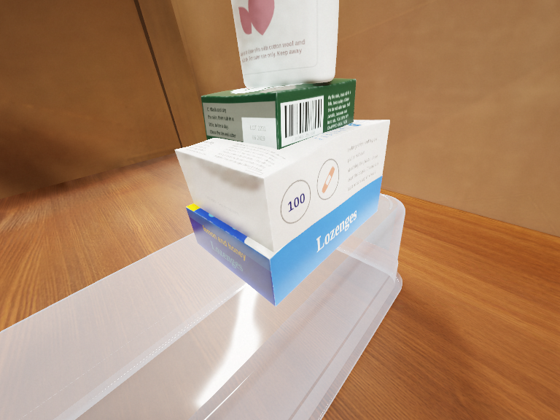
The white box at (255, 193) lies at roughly 8.8 cm from the camera.
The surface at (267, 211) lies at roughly 8.8 cm from the camera.
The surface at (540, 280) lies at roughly 22.5 cm from the camera.
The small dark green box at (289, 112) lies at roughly 9.6 cm from the camera.
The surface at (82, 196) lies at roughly 53.0 cm from the camera.
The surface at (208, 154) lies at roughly 11.1 cm from the camera.
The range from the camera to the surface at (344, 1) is 33.9 cm.
